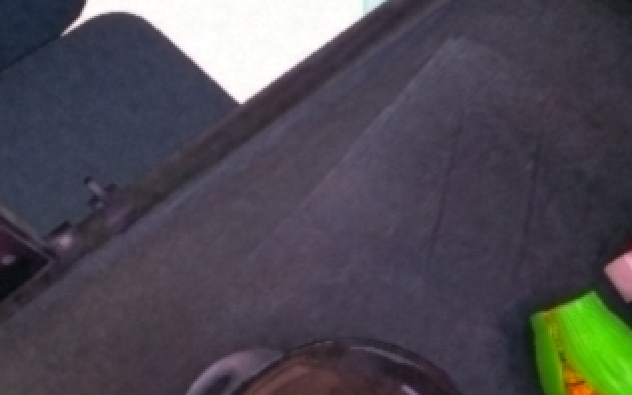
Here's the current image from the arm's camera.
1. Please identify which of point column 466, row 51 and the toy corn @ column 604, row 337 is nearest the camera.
The toy corn @ column 604, row 337.
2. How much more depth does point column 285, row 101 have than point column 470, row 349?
83 millimetres.
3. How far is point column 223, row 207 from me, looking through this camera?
280 millimetres.
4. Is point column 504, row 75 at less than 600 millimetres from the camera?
Yep.
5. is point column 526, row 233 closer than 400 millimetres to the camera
Yep.
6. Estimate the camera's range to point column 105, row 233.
277 millimetres.
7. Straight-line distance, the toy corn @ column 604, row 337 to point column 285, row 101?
225 millimetres.
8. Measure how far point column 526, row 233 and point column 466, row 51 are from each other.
135 millimetres.
